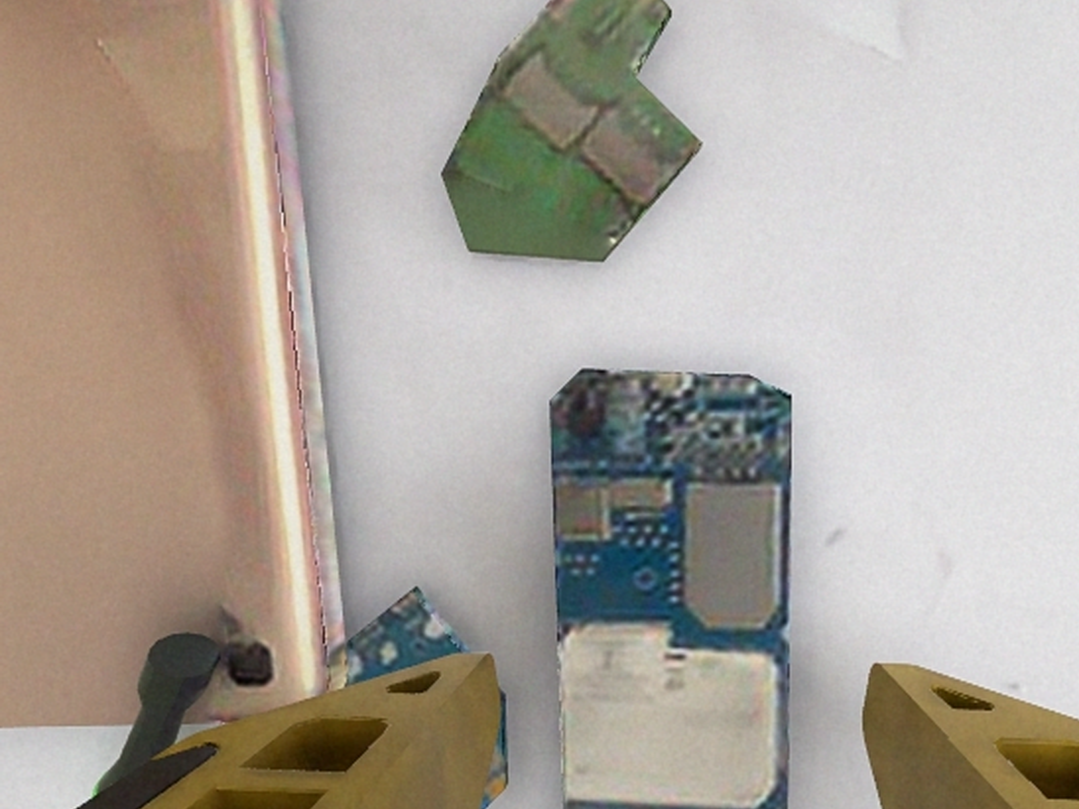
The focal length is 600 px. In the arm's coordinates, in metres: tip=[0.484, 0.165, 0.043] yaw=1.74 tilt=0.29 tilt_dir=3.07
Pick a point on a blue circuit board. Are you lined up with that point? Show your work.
Blue circuit board: at (642, 491)
Spot straight below the gripper: (666, 611)
Offset right in the image: about -0.004 m
Offset up in the image: about 0.024 m
Image right, in the arm's axes = (cos(yaw), sin(yaw)) = (cos(1.74), sin(1.74)) = (-0.168, 0.986)
Image up, in the arm's axes = (-sin(yaw), cos(yaw)) = (-0.986, -0.168)
Move = offset right * image right + offset up * image up = -0.004 * (-0.168, 0.986) + 0.024 * (-0.986, -0.168) = (-0.023, -0.008) m
Target = tip + move = (0.484, 0.165) + (-0.023, -0.008) = (0.461, 0.157) m
Distance to move = sqrt((-0.023)^2 + (-0.008)^2) = 0.024 m
Lined up (within 0.02 m)? 0.024 >= 0.02, so no
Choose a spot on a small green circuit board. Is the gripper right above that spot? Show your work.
Small green circuit board: at (540, 111)
Spot straight below the gripper: (666, 611)
Offset right in the image: about -0.022 m
Offset up in the image: about 0.095 m
Image right, in the arm's axes = (cos(yaw), sin(yaw)) = (cos(1.74), sin(1.74)) = (-0.168, 0.986)
Image up, in the arm's axes = (-sin(yaw), cos(yaw)) = (-0.986, -0.168)
Move = offset right * image right + offset up * image up = -0.022 * (-0.168, 0.986) + 0.095 * (-0.986, -0.168) = (-0.090, -0.038) m
Target = tip + move = (0.484, 0.165) + (-0.090, -0.038) = (0.394, 0.127) m
Distance to move = sqrt((-0.090)^2 + (-0.038)^2) = 0.098 m
Lined up (within 0.02 m)? 0.098 >= 0.02, so no
